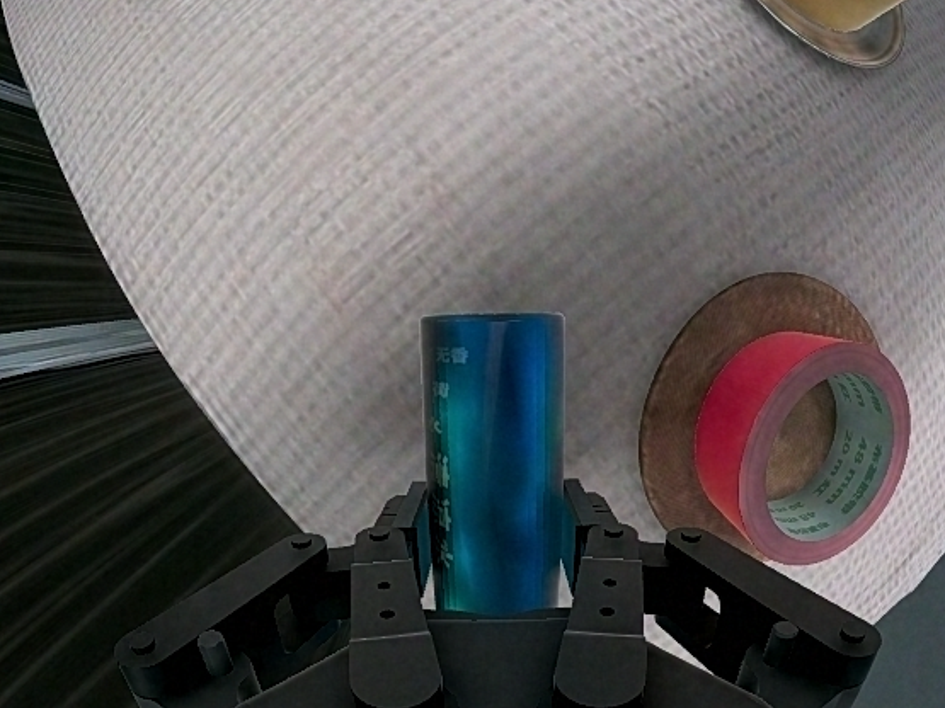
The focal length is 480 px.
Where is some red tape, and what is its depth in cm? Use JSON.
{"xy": [727, 438], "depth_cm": 17.8}
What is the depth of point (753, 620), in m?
0.074
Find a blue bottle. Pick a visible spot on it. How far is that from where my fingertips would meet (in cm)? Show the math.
Where the fingertips would meet: pixel (495, 514), depth ≈ 14.9 cm
Blue bottle: pixel (498, 465), depth ≈ 11.6 cm
Ahead = object depth - fingertip depth = 11.6 - 14.9 = -3.3 cm
Right of the fingertips ≈ 0.0 cm
Down from the fingertips ≈ -2.2 cm
Total distance = √(ahead² + right² + down²) = √((-3.3)² + 0.0² + (-2.2)²) = 4.0 cm
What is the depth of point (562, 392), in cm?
12.6
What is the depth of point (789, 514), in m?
0.199
